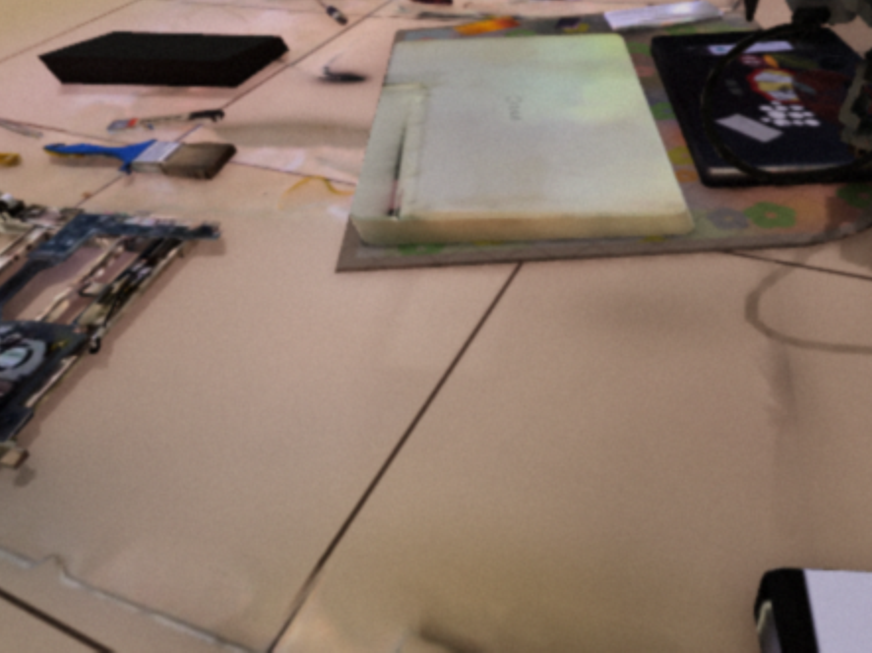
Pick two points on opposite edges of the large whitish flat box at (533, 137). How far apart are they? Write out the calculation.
True size ≈ 24.8 cm
Edge pixels: (368, 143), (659, 133)
Apparent size = √((659 - 368)² + (143 - 133)²) = 291 px
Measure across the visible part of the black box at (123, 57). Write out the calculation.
True size ≈ 26.7 cm
Edge pixels: (37, 56), (273, 61)
Apparent size = √((273 - 37)² + (61 - 56)²) = 236 px
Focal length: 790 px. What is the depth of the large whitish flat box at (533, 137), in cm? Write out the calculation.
Depth = focal length · true size / apparent size = 790 · 24.8 / 291 = 67.3 cm
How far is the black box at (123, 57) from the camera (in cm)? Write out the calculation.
Depth = focal length · true size / apparent size = 790 · 26.7 / 236 = 89.4 cm
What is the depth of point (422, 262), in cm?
57.9
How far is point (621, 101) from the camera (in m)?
0.72
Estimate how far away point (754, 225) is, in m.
0.58
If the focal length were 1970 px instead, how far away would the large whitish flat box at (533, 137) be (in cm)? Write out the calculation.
Depth = focal length · true size / apparent size = 1970 · 24.8 / 291 = 167.9 cm
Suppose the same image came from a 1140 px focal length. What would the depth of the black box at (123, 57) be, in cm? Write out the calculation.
Depth = focal length · true size / apparent size = 1140 · 26.7 / 236 = 129.0 cm
